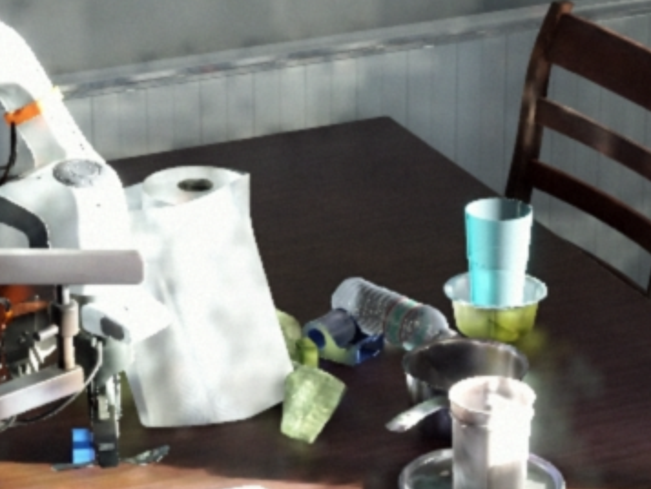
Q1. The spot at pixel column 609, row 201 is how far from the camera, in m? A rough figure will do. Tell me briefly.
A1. About 4.5 meters.

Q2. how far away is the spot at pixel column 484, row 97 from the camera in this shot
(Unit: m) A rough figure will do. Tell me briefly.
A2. About 4.7 meters.

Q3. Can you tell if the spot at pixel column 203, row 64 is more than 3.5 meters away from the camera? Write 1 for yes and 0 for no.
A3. 1

